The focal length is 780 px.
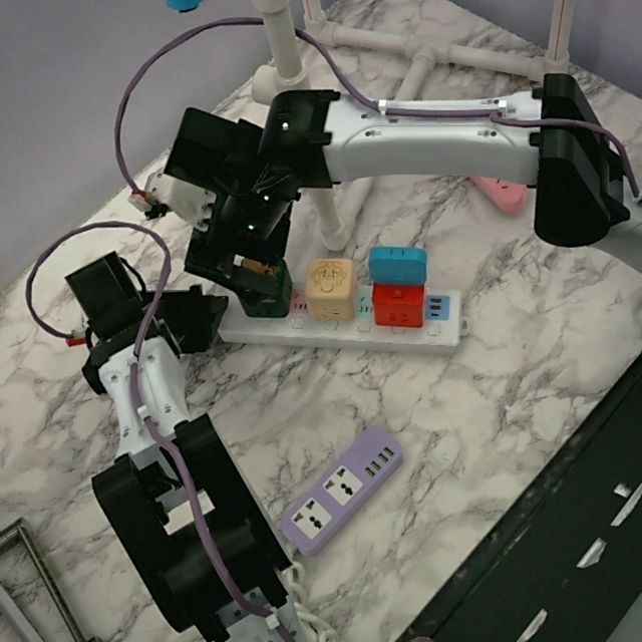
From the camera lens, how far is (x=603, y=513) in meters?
0.837

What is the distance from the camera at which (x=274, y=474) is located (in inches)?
35.85

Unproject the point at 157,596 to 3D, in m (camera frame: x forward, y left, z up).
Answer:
(0.513, 0.108, -0.182)

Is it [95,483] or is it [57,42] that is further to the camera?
[57,42]

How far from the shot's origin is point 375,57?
120.3cm

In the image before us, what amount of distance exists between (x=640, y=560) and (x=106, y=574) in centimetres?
58.4

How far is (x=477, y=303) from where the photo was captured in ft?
3.212

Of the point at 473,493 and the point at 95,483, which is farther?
the point at 473,493

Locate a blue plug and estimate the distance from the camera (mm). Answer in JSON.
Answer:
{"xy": [403, 258], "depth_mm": 852}

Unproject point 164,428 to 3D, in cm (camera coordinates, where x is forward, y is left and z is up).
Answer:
(55.0, 11.1, -7.6)

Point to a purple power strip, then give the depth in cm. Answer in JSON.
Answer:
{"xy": [305, 526], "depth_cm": 84.6}

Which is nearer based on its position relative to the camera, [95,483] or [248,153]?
[95,483]

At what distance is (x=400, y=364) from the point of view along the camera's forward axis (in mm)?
954

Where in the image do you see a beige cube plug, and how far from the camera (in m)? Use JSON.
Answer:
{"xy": [321, 286], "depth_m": 0.918}

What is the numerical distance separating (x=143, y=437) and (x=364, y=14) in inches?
36.56

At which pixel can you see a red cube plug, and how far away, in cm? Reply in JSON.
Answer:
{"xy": [387, 298], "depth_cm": 89.7}

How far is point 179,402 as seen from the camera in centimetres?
60.8

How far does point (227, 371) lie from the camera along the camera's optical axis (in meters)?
0.983

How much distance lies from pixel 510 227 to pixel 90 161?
0.588 m

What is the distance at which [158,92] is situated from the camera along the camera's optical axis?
3.656ft

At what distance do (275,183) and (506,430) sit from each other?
1.373ft
